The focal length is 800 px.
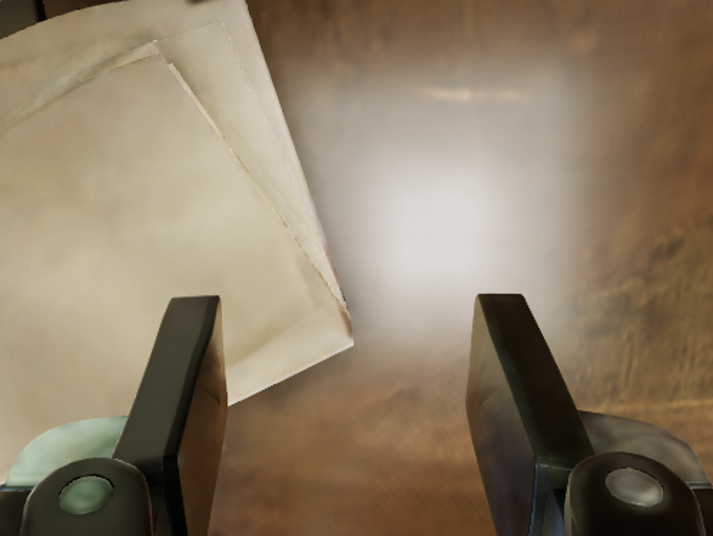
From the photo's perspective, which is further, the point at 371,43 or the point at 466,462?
the point at 466,462

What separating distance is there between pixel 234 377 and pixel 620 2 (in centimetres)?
14.3

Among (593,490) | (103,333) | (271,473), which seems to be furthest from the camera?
(271,473)

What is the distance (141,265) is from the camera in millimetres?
214

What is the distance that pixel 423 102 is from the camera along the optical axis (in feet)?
0.68

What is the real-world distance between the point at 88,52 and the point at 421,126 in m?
0.09

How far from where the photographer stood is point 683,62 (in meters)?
0.21

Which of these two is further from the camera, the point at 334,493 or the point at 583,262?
the point at 334,493

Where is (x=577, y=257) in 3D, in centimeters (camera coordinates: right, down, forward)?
(6.3, -0.3, 23.0)

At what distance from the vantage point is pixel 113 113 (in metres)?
0.20

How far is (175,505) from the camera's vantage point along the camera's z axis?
0.09 m

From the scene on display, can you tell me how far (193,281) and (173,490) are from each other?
135 mm

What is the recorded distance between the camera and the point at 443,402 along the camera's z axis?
0.809 feet

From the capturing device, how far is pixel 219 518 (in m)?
0.26

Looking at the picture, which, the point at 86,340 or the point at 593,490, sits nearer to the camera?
the point at 593,490

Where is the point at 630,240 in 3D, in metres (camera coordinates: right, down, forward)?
(0.078, -0.008, 0.230)

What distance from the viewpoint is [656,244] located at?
231 mm

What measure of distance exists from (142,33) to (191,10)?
0.043ft

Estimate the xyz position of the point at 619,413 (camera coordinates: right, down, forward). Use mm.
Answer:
(82, 46, 255)

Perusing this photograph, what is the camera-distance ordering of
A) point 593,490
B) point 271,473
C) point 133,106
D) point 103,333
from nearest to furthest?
point 593,490 → point 133,106 → point 103,333 → point 271,473

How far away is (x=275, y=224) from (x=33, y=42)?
7.4 centimetres

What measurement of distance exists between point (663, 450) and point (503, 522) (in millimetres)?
22

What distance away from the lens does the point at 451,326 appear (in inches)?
9.28
